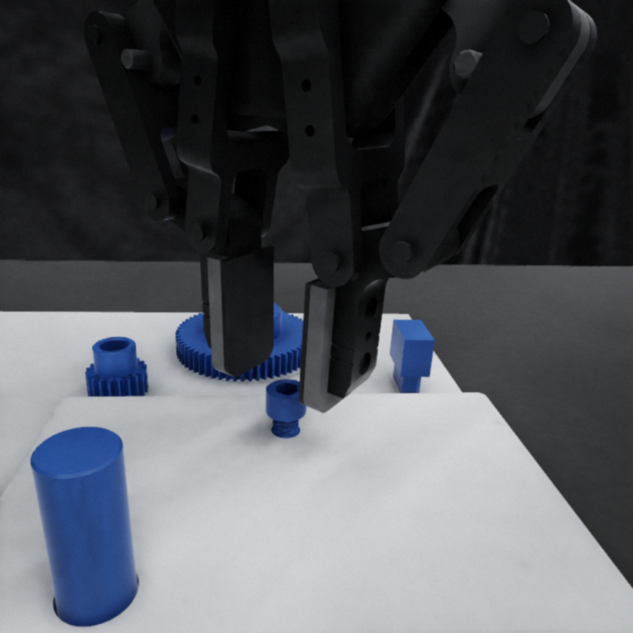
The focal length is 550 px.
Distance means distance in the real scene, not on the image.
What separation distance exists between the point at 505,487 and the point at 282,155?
11.4 cm

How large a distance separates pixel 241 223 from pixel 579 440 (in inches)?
6.18

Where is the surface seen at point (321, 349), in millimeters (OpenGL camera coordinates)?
(1, -8, -143)

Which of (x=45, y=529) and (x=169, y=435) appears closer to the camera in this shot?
(x=45, y=529)

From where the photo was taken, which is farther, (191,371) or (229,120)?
(191,371)

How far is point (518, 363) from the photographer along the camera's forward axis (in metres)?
0.279

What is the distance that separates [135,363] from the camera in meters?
0.215

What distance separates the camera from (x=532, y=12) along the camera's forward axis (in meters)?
0.093

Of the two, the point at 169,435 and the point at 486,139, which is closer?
the point at 486,139

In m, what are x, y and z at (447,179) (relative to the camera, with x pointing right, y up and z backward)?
(0.026, 0.027, -0.110)

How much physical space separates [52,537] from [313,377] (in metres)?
0.070

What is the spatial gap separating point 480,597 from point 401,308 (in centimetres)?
23.1

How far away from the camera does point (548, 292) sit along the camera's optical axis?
0.386m

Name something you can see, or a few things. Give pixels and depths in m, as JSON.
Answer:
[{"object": "small blue fastener", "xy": [288, 406], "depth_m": 0.166}, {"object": "blue peg", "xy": [65, 480], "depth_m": 0.097}]

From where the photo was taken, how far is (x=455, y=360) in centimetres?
27.8

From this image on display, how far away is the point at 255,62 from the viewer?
0.423 feet

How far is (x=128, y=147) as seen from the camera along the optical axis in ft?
0.527

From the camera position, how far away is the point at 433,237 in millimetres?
116
